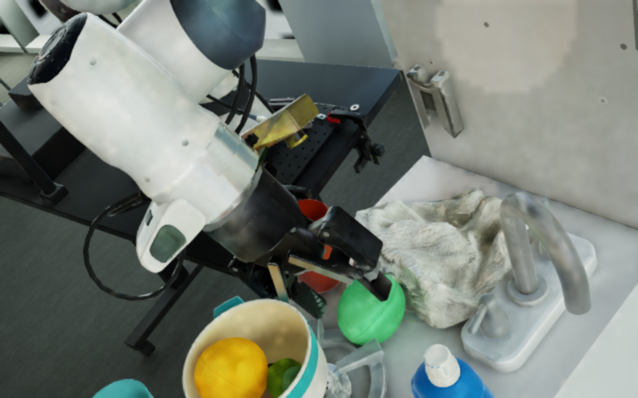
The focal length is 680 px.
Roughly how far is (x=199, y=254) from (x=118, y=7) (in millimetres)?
658

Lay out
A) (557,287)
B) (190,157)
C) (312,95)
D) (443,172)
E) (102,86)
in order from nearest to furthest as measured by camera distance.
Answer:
1. (102,86)
2. (190,157)
3. (557,287)
4. (443,172)
5. (312,95)

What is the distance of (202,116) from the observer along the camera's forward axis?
21.05 inches

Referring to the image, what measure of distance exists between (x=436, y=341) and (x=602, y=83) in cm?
27.4

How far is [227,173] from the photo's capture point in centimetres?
53.2

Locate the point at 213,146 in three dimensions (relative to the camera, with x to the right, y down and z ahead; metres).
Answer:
(-0.082, -0.041, 0.527)

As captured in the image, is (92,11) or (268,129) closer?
(268,129)

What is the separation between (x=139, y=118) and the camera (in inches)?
19.58

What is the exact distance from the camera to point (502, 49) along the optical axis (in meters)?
0.61

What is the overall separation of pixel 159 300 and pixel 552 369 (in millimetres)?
2059

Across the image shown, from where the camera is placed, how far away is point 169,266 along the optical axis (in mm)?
2432

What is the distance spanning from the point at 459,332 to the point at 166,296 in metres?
1.97

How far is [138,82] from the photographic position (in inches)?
19.53

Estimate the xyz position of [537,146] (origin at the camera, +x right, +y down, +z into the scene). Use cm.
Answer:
(21.7, -5.2, 67.2)

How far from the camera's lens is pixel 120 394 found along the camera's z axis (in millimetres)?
646

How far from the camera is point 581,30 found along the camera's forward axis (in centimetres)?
53.6

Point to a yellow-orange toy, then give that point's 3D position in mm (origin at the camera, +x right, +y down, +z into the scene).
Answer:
[240,358], at (-69, 141, 600)

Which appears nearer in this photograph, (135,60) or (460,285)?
(135,60)
